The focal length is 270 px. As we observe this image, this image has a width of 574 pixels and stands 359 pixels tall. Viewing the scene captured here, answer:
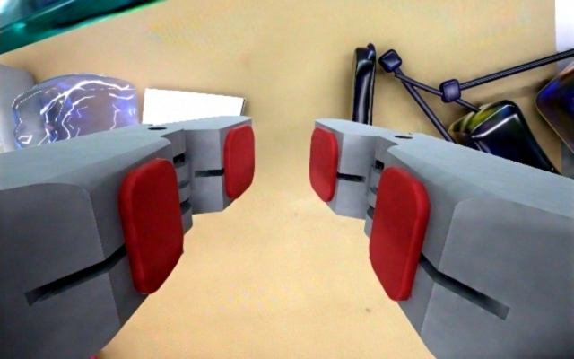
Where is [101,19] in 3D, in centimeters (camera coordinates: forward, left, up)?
(21.8, 15.2, 13.1)

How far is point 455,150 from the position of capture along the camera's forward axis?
0.07 meters

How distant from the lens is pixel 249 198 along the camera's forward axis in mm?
235

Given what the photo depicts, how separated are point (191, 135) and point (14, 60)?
0.25 meters

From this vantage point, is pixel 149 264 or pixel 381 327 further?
pixel 381 327

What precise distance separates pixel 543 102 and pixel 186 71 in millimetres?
263

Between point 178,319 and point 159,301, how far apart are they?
0.03m

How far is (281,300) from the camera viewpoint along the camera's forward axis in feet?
0.83

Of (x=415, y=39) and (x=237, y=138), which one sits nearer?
(x=237, y=138)

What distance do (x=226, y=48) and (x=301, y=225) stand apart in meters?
0.16

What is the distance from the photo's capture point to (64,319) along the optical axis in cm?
4.7

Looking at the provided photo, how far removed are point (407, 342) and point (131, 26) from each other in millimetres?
367

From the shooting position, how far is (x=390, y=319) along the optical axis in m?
0.25

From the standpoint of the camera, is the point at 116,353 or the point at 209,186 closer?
the point at 209,186

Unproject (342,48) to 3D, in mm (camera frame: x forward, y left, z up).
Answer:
(201, -42, 99)

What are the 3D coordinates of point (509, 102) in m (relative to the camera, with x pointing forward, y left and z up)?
(0.171, -0.144, 0.049)

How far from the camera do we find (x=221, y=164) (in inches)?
4.09

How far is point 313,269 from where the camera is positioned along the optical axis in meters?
0.24

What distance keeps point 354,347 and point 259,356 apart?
0.316 ft

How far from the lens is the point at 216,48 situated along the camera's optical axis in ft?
0.69

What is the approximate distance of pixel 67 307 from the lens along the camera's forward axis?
0.05 meters

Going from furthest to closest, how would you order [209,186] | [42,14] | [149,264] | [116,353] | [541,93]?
[116,353], [42,14], [541,93], [209,186], [149,264]

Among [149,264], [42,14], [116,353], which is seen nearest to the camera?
[149,264]
